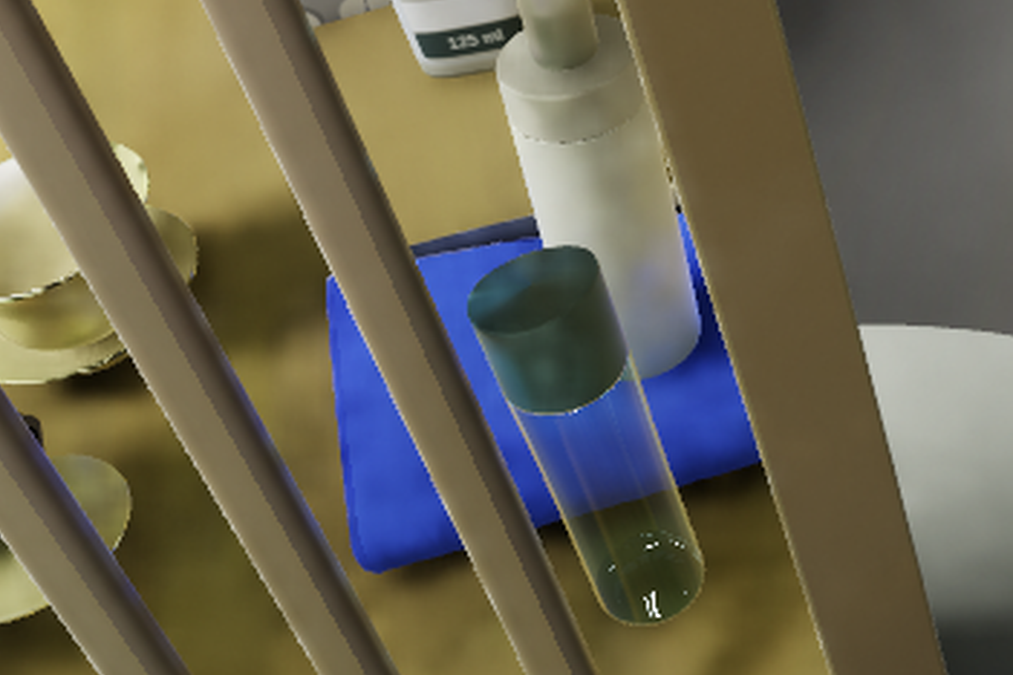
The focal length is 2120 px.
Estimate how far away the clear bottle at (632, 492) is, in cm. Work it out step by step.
Real size: about 3.5 cm
Edge pixels: (565, 522), (672, 476)
Size in pixels = sqrt((672 - 565)^2 + (522 - 476)^2) = 116 px
Depth = focal length * real size / size in pixels = 2120 * 3.5 / 116 = 64.0 cm
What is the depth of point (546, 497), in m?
0.694
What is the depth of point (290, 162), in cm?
44.0
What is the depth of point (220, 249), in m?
0.854
